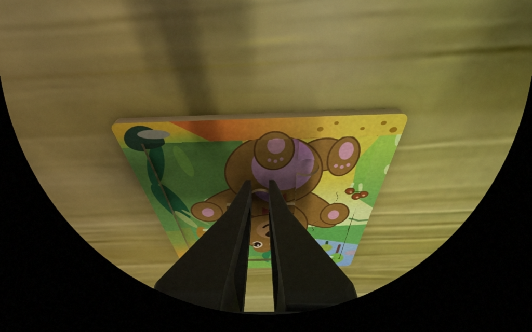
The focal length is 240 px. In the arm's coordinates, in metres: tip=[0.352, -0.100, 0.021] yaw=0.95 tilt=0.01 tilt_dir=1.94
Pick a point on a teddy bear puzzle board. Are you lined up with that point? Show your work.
Teddy bear puzzle board: pixel (208, 147)
Going straight down, the gripper lands at: (260, 175)
Offset right in the image ≈ -0.028 m
Offset up in the image ≈ 0.022 m
Image right, in the arm's axes = (cos(yaw), sin(yaw)) = (cos(0.95), sin(0.95)) = (0.582, 0.813)
Image up, in the arm's axes = (-sin(yaw), cos(yaw)) = (-0.813, 0.582)
Move = offset right × image right + offset up × image up = -0.028 × (0.582, 0.813) + 0.022 × (-0.813, 0.582) = (-0.034, -0.010) m
New position = tip + move = (0.352, -0.100) + (-0.034, -0.010) = (0.318, -0.110) m
Length of the move = √((-0.034)² + (-0.010)²) = 0.035 m
Lined up (within 0.02 m)? 0.035 ≥ 0.02, so no
